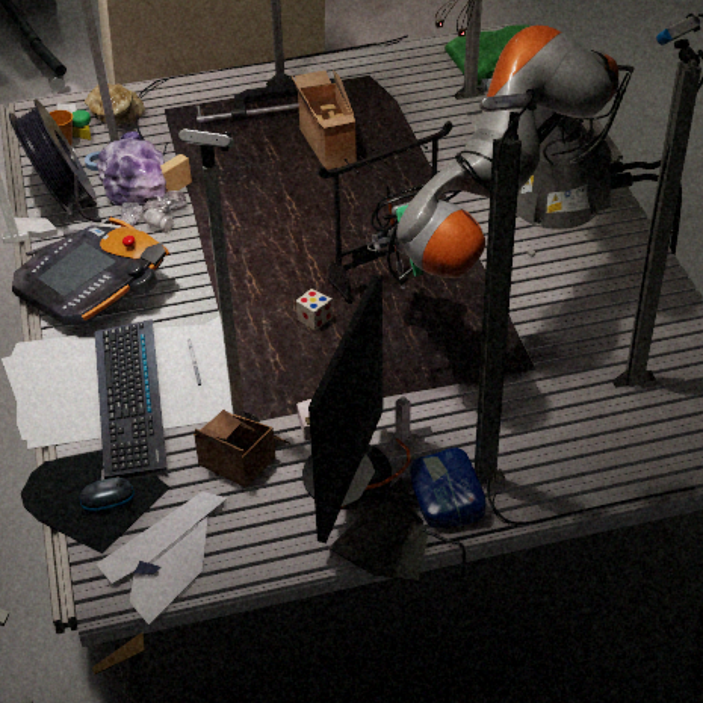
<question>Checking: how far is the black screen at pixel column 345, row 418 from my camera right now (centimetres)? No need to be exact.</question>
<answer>It's about 220 cm away.</answer>
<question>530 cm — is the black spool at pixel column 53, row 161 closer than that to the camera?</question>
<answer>Yes.</answer>
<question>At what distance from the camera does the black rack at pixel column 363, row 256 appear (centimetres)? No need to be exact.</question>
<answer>The camera is 286 cm from the black rack at pixel column 363, row 256.</answer>
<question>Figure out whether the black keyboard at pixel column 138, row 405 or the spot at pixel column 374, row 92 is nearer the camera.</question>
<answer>The black keyboard at pixel column 138, row 405.</answer>
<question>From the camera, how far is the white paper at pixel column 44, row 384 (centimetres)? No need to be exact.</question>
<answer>About 270 cm.</answer>
